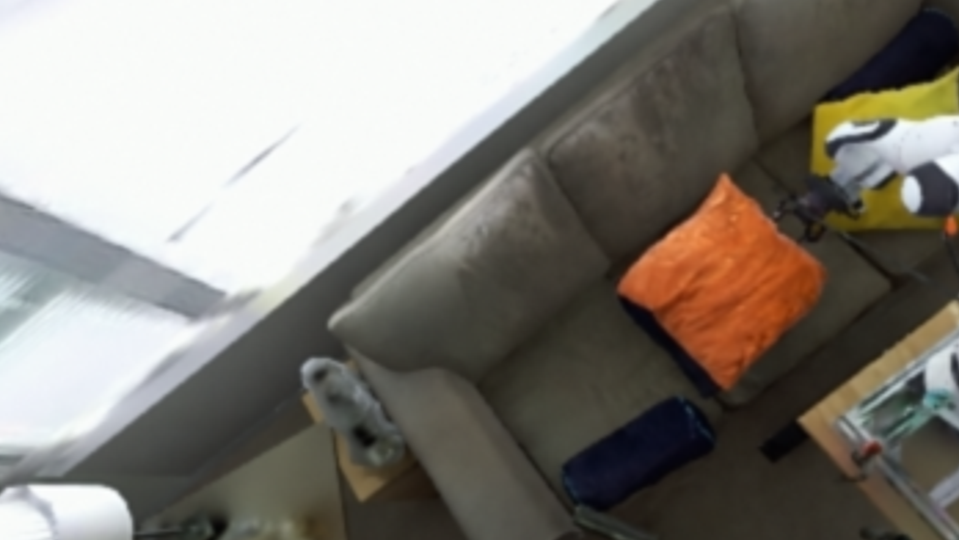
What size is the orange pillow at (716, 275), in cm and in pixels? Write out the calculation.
Physical size ≈ 37.4 cm
Edges: (671, 231), (779, 336)
Size in the image = sqrt((779 - 671)^2 + (336 - 231)^2) = 151 px
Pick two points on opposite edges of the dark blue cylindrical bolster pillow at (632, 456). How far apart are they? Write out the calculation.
Physical size ≈ 42.4 cm
Edges: (568, 493), (705, 415)
Size in the image = sqrt((705 - 568)^2 + (493 - 415)^2) = 158 px
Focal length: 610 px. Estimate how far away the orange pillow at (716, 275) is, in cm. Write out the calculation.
Depth = focal length * physical size / size in the image = 610 * 37.4 / 151 = 151.1 cm
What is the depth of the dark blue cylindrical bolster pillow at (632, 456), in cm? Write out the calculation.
Depth = focal length * physical size / size in the image = 610 * 42.4 / 158 = 163.7 cm
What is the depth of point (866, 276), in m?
1.750
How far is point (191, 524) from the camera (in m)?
1.949
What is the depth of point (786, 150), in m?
1.867
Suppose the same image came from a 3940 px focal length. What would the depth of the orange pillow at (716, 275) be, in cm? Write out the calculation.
Depth = focal length * physical size / size in the image = 3940 * 37.4 / 151 = 975.9 cm
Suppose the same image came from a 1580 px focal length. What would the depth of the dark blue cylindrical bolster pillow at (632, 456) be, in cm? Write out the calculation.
Depth = focal length * physical size / size in the image = 1580 * 42.4 / 158 = 424.0 cm
